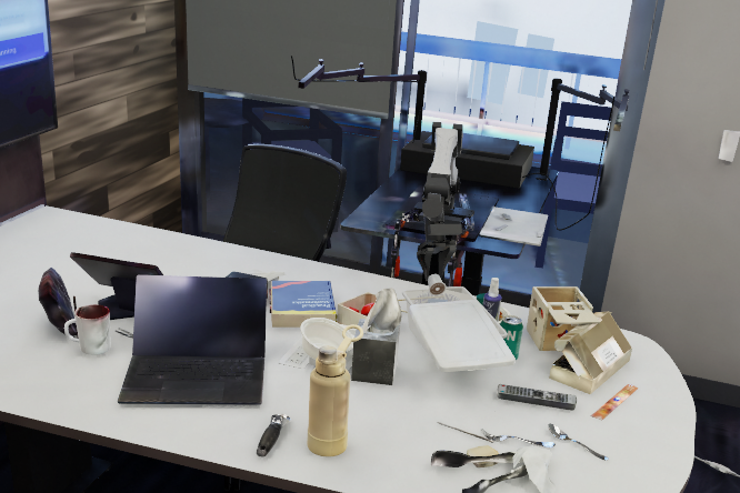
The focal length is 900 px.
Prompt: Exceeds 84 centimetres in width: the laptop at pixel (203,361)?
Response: No.

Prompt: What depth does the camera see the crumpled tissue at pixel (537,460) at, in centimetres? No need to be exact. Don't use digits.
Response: Two hundred two centimetres.

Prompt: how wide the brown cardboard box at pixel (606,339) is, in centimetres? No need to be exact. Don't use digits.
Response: Sixteen centimetres.

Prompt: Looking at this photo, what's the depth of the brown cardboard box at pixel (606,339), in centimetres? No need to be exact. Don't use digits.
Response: Two hundred forty-eight centimetres.

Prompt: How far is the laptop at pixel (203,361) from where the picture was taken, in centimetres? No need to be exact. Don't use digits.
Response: Two hundred thirty-five centimetres.

